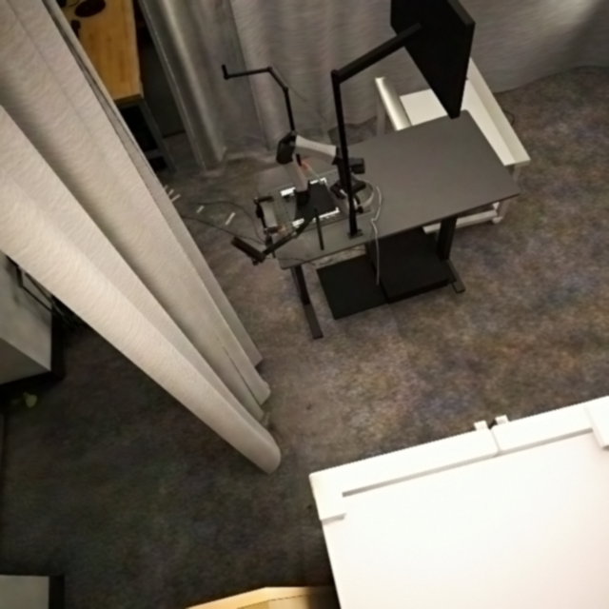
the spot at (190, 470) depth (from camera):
3.05 m.
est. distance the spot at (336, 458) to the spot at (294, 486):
0.28 m.
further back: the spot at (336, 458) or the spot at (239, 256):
The spot at (239, 256).
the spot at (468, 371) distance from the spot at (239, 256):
1.74 m.
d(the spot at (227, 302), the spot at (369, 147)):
1.11 m.
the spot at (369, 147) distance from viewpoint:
2.75 m.
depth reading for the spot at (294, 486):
2.94 m.
